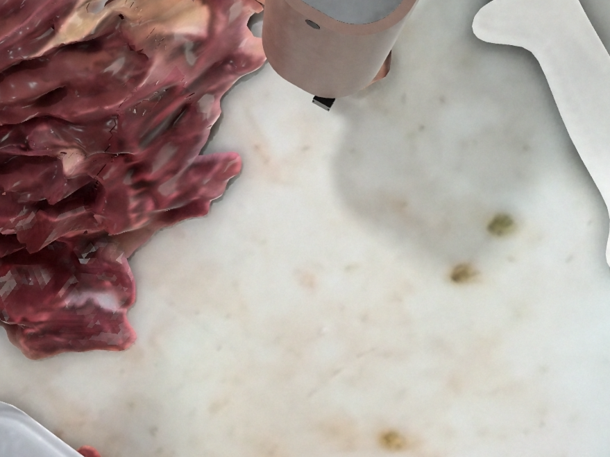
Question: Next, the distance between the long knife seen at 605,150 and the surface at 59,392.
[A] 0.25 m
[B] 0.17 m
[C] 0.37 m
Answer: A

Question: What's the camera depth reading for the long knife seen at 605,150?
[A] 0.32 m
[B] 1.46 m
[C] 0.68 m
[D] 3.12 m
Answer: C

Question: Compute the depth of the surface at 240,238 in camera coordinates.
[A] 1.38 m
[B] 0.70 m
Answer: B

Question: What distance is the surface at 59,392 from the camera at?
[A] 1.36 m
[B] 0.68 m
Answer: B

